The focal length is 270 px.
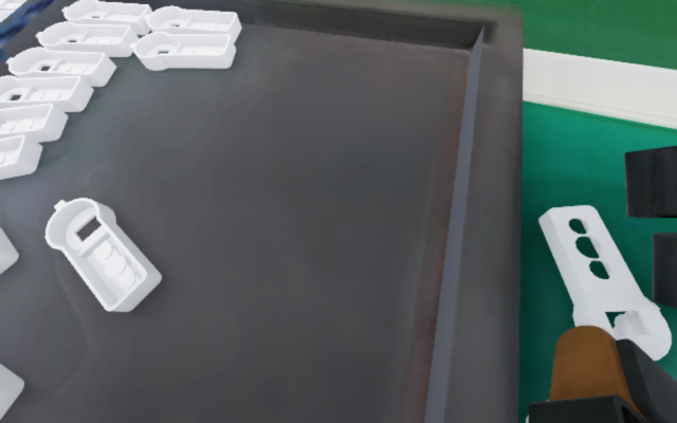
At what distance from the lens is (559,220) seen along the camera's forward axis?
4.09 inches

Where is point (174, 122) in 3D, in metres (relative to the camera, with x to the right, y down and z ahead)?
(-0.084, -0.046, 0.136)

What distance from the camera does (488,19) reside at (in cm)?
13.4

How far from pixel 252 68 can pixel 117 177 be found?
0.088 metres

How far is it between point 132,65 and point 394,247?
0.181m

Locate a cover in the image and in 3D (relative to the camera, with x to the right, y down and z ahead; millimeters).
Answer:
[42, 90], at (-164, -67, 147)

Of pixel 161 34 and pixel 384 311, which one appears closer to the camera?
pixel 384 311

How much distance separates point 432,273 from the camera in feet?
0.326

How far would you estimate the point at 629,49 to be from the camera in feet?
0.539

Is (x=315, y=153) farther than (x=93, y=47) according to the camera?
No

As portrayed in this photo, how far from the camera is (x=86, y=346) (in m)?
0.095

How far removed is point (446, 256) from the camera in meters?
0.100

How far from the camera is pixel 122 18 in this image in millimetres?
166

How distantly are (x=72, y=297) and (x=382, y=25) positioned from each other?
0.191 meters

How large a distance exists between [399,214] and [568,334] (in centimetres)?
6.7

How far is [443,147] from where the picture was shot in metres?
0.121

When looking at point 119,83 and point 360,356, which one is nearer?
point 360,356

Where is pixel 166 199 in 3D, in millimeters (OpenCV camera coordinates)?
(-76, -5, 118)
